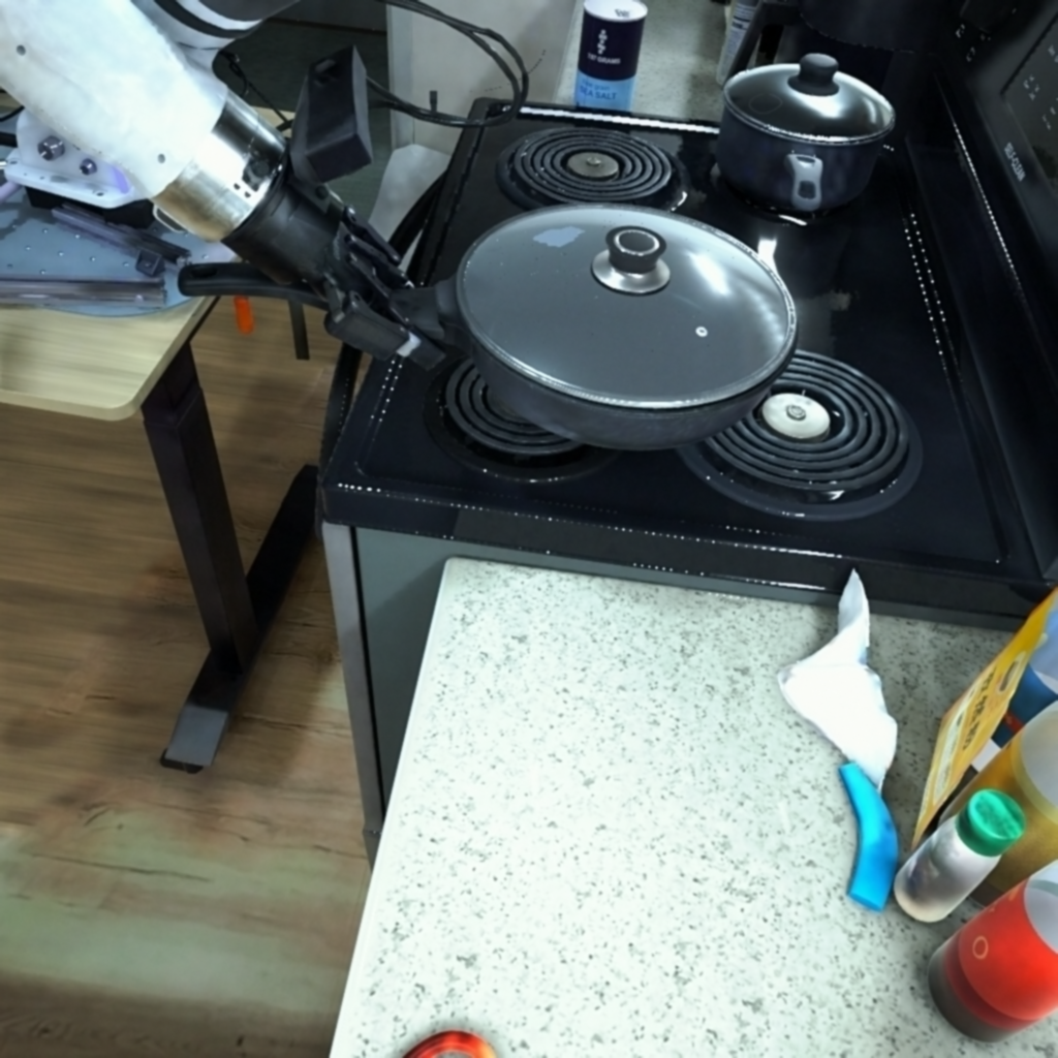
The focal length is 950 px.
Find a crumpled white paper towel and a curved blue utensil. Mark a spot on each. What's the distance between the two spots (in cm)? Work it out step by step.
Crumpled white paper towel: pixel (815, 695), depth ≈ 68.7 cm
Curved blue utensil: pixel (877, 825), depth ≈ 63.7 cm
Offset across the image ≈ 8.2 cm
Depth offset = 68.7 - 63.7 = 5.0 cm
Total distance = sqrt(offset across the image^2 + depth offset^2) = sqrt(8.2^2 + 5.0^2) = 9.6 cm
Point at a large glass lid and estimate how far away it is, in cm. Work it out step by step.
Position in the image: (590, 308)
Opposite edges: (456, 277), (795, 333)
Apparent size = sqrt((795 - 456)^2 + (333 - 277)^2) = 344 px
Actual size ≈ 26.4 cm
Distance = focal length * actual size / apparent size = 950 * 26.4 / 344 = 72.9 cm
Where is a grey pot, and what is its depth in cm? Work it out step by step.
Position in the image: (765, 175)
Opposite edges: (717, 141), (871, 172)
Apparent size = sqrt((871 - 717)^2 + (172 - 141)^2) = 157 px
Actual size ≈ 17.8 cm
Distance = focal length * actual size / apparent size = 950 * 17.8 / 157 = 107.7 cm
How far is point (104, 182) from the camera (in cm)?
110.5
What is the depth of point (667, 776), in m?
0.661
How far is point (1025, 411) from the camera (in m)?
0.789
